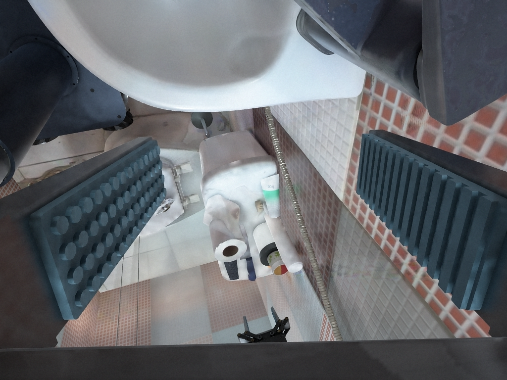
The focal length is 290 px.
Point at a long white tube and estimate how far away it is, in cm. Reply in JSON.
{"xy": [288, 253], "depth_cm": 77.5}
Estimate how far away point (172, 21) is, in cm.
32.8
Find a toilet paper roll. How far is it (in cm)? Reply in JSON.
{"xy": [228, 225], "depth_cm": 80.0}
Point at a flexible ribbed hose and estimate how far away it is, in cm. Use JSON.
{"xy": [285, 176], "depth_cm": 63.9}
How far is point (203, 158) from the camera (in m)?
0.936
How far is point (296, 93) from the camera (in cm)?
34.4
